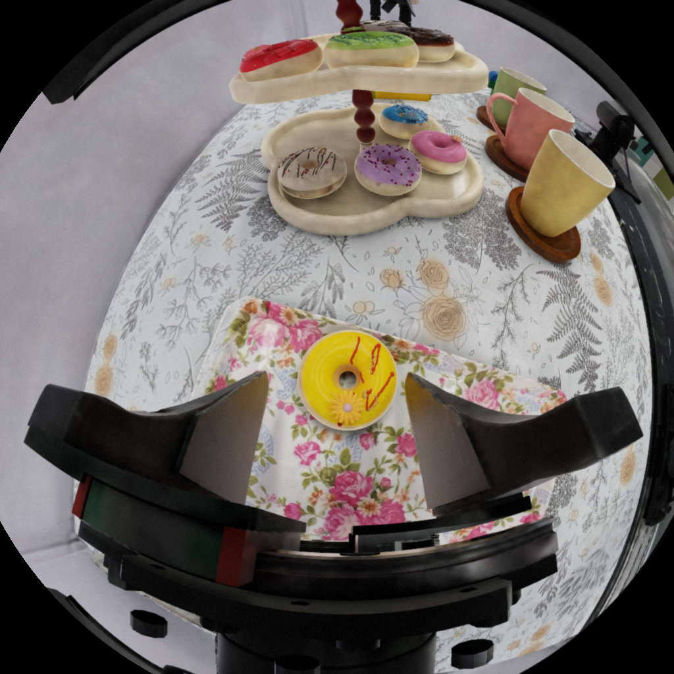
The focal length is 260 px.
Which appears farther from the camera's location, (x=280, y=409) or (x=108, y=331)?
(x=108, y=331)

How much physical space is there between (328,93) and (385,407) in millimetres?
212

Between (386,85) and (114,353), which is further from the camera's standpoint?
(114,353)

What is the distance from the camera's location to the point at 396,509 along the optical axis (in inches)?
6.36

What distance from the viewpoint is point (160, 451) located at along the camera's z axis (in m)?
0.056

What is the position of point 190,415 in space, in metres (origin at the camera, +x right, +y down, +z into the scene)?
(-0.047, 0.025, 0.073)

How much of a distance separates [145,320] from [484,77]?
37.0cm

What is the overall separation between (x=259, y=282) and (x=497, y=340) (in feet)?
0.706

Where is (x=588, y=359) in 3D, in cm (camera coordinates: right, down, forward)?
(25.7, 2.3, 18.2)

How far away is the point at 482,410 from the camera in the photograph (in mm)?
80

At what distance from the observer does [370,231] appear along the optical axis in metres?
0.231

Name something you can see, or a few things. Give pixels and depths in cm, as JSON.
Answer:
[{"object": "pink cup", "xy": [527, 111], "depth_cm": 17.1}, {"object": "yellow donut", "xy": [364, 363], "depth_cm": 16.8}, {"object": "brown saucer", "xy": [558, 249], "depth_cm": 20.9}, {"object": "yellow cup", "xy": [552, 201], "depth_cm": 16.8}, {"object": "blue donut", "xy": [404, 126], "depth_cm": 25.0}]

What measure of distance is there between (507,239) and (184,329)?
13.24 inches

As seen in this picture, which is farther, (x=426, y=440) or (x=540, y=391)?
(x=540, y=391)

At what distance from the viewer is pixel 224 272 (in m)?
0.234

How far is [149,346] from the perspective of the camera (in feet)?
0.716

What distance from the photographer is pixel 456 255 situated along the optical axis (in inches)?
8.76

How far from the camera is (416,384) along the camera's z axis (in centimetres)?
12.5
